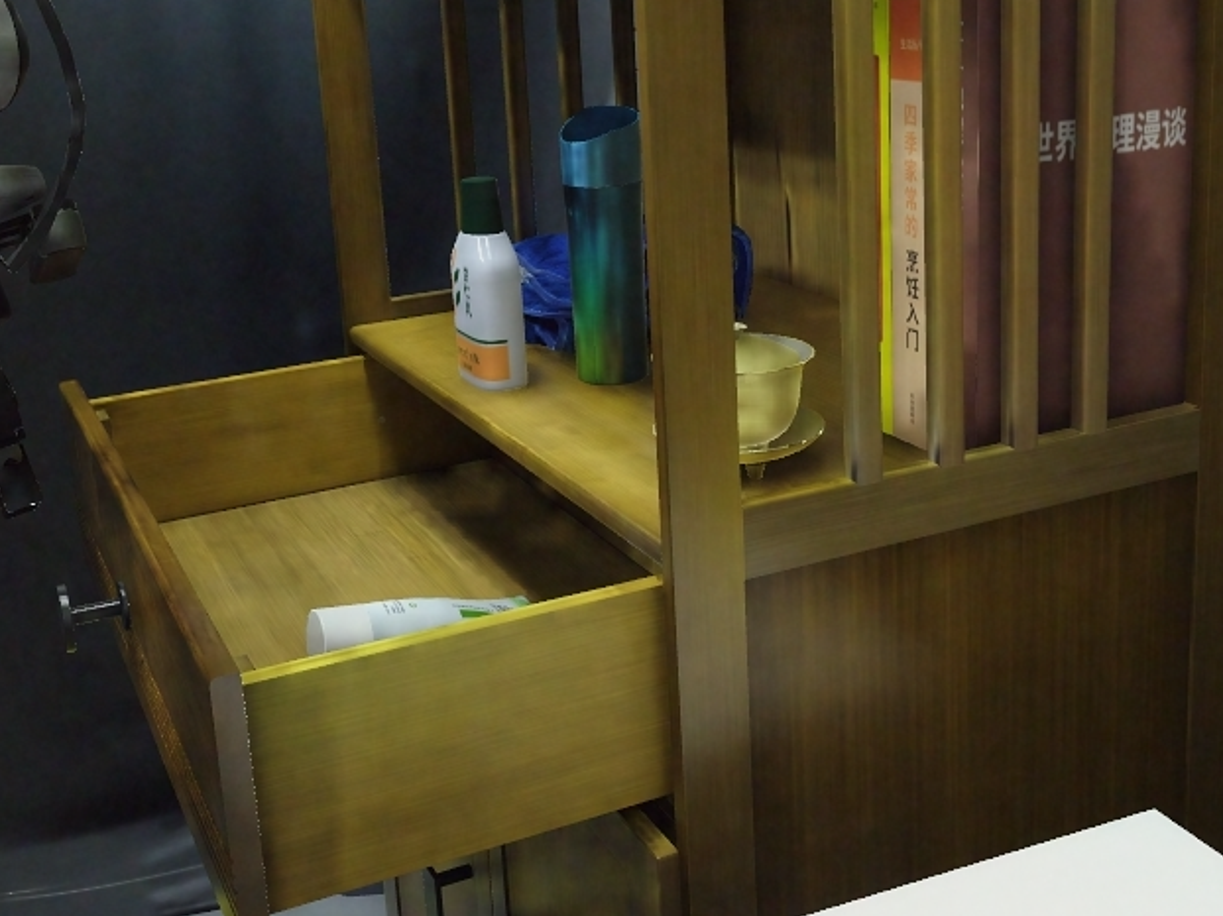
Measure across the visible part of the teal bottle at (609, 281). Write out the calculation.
Real span ≈ 14.6 cm
Edge pixels: (602, 187), (617, 385)
Span in the image = √((617 − 602)² + (385 − 187)²) = 199 px
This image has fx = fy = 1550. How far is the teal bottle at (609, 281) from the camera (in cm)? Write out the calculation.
Depth = focal length × real span / span in the image = 1550 × 14.6 / 199 = 113.7 cm
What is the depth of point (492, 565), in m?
1.173
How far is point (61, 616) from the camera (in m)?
0.991
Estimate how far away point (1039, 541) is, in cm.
92.1
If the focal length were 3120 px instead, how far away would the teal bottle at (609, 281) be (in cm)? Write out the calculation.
Depth = focal length × real span / span in the image = 3120 × 14.6 / 199 = 228.9 cm
